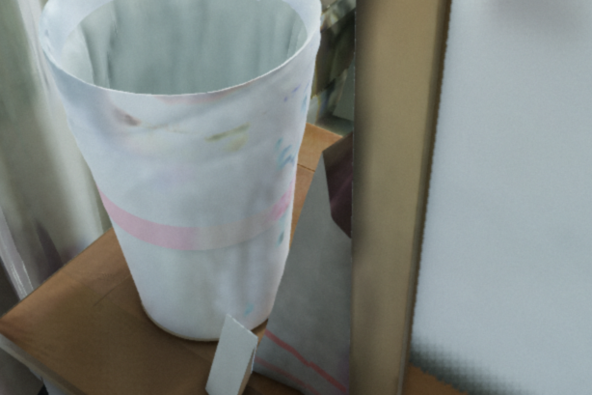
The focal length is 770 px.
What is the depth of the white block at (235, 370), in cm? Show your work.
Real size ~ 3.8 cm
Edge pixels: (212, 364), (250, 375)
Size in the image = sqrt((250 - 212)**2 + (375 - 364)**2) = 40 px
Depth = focal length * real size / size in the image = 770 * 3.8 / 40 = 73.2 cm
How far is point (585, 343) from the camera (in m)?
0.433
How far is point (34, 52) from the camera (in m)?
1.249
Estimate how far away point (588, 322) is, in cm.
42.1
